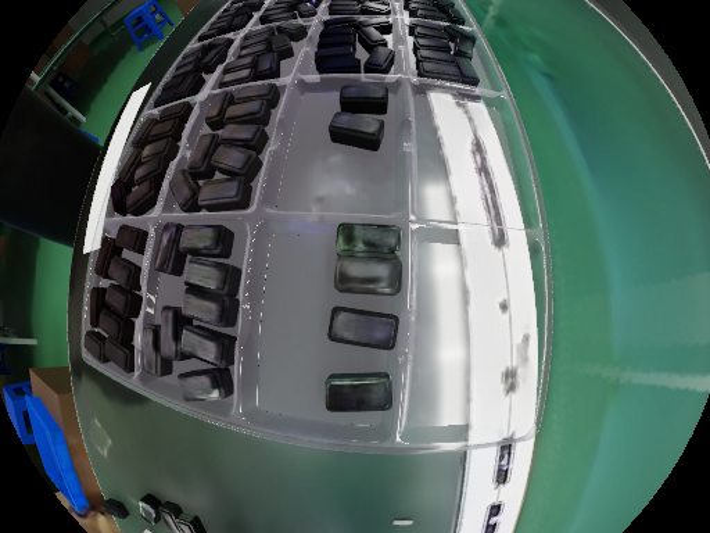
Please determine whether the spot at (541, 56) is closer to the camera than the small black block located at (370, 127). Yes or no?
=> No.
Compute the depth of the dark rectangular block located at (192, 336) in camera coordinates. Roughly is fine.
=> 4 inches or so.
How far away does the spot at (254, 9) sit from the point where this was shot? Roughly is fine.
=> Roughly 7 inches.
Relative to the spot at (585, 379), how far back does the spot at (382, 52) sit? Roughly is fine.
=> Depth difference is 1 inch.
